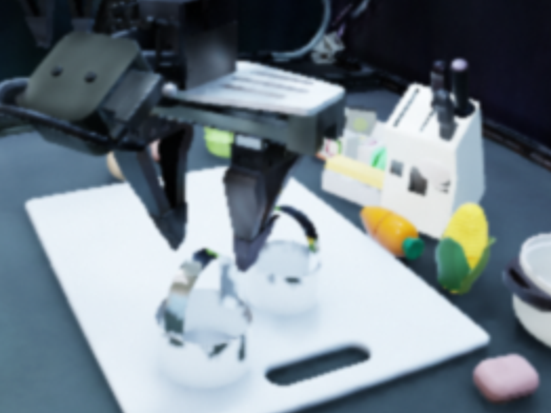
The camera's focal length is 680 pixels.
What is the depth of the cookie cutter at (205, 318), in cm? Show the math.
Physical size: about 8.7 cm
Edge pixels: (205, 249), (205, 387)
Size in pixels = 387 - 249 = 138 px
Distance = focal length * physical size / size in pixels = 680 * 8.7 / 138 = 42.9 cm
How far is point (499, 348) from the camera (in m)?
0.487
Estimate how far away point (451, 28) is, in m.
0.920
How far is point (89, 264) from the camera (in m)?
0.559
